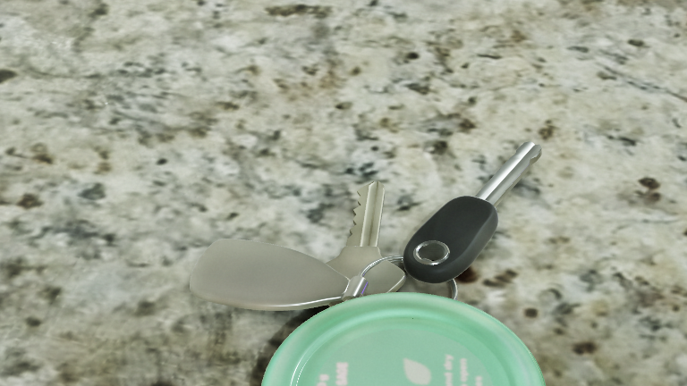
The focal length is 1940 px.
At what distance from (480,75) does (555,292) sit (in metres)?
0.091

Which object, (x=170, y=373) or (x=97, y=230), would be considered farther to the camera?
(x=97, y=230)

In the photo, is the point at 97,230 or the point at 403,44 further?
the point at 403,44

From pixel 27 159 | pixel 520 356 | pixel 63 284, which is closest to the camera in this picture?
pixel 520 356

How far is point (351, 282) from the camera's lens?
1.660 feet

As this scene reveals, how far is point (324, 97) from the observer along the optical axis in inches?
22.46

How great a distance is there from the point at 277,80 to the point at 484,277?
0.329 feet

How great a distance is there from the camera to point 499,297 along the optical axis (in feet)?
1.674

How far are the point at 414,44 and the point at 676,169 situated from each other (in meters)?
0.092

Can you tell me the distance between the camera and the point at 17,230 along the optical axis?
0.532m

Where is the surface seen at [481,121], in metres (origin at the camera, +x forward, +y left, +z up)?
(0.562, -0.040, 0.021)

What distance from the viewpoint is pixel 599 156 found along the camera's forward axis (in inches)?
21.64

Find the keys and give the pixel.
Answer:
(212,280)

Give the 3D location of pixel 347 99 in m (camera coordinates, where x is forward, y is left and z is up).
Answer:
(0.570, -0.001, 0.027)

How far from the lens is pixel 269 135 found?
55.9cm

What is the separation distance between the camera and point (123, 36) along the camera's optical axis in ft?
1.946

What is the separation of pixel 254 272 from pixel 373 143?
6.4 centimetres

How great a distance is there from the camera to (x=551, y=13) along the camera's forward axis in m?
0.598
